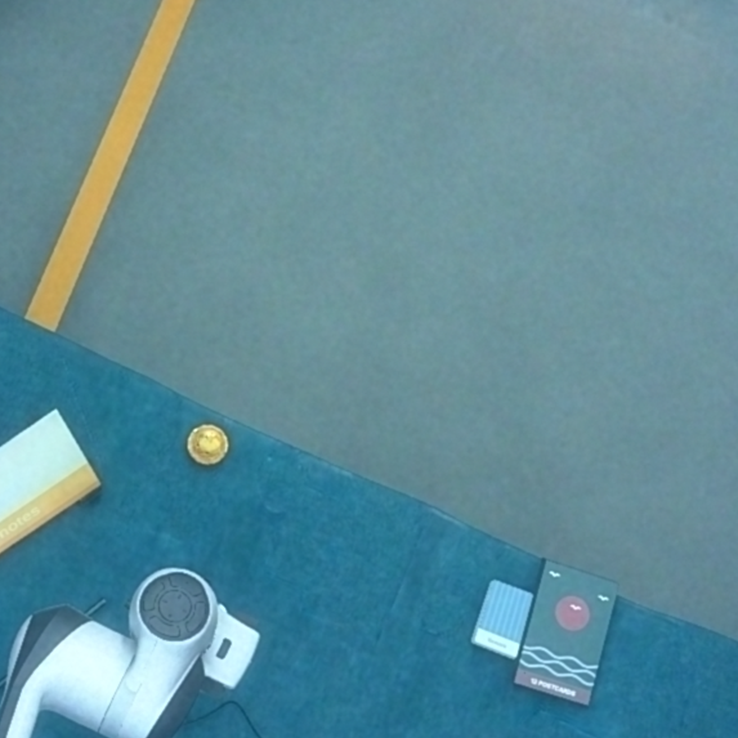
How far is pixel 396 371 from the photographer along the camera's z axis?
4024 mm

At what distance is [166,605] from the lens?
8.238ft

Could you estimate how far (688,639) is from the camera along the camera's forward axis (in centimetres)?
321.5

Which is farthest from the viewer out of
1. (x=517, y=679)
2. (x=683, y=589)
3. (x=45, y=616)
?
(x=683, y=589)

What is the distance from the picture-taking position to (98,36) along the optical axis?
410.2cm

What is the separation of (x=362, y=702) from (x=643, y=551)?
95.0 cm

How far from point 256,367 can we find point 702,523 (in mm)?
726

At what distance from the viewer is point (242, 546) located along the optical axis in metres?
3.19

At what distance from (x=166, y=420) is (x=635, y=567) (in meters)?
1.04

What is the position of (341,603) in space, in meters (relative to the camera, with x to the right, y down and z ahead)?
(-0.033, 0.286, 3.182)

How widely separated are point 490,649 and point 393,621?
0.403 feet

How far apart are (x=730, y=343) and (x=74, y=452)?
52.93 inches

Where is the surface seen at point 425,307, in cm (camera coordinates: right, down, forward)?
(8.8, -9.6, 405.2)

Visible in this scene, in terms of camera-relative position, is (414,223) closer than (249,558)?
No

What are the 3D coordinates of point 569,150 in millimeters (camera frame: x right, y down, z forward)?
(318, -346, 4135)

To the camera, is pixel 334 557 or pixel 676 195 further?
pixel 676 195

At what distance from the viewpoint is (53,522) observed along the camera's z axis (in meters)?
3.17

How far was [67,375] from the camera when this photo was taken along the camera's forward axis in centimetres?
321.4

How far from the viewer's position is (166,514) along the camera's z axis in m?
3.19

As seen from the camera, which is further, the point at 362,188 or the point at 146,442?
the point at 362,188

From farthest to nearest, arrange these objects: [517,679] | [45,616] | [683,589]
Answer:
[683,589]
[517,679]
[45,616]

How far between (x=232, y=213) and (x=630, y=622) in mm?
1143

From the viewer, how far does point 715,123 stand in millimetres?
4170
